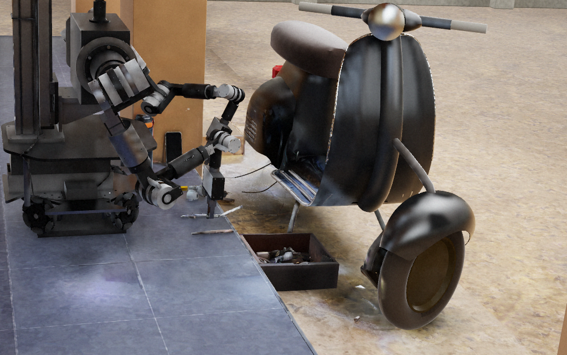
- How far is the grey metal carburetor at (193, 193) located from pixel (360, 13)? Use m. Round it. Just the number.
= 1.0
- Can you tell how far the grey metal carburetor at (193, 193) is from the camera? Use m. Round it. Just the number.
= 3.8
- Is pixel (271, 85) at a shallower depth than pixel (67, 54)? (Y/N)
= N.
